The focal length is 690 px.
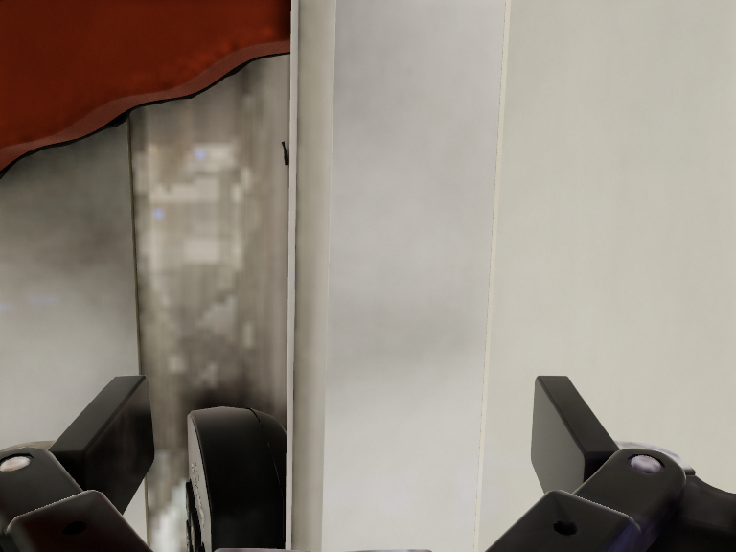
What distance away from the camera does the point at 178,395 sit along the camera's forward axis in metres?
0.183

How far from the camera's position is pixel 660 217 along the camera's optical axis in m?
0.251

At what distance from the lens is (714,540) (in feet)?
0.334

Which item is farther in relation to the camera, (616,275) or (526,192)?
(616,275)

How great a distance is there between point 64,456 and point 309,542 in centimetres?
5.2

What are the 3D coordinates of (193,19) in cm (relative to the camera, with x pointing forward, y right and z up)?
(12.0, -3.0, 4.5)

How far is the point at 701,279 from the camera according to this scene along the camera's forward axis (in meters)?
0.264

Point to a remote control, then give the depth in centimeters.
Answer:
(247,517), 14.1 centimeters

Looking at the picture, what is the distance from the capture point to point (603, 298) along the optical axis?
0.253 metres

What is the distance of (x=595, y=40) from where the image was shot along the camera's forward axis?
0.225m

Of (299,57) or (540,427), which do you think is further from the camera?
(540,427)

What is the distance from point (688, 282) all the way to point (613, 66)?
0.294ft

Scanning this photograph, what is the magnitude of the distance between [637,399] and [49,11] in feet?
0.790

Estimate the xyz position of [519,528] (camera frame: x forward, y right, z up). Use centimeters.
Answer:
(8.5, 1.9, -3.1)

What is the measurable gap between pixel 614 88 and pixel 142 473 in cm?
18.8

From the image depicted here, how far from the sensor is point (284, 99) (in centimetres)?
16.3

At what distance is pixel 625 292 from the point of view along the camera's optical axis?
25.5cm

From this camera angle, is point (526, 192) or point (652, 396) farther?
point (652, 396)
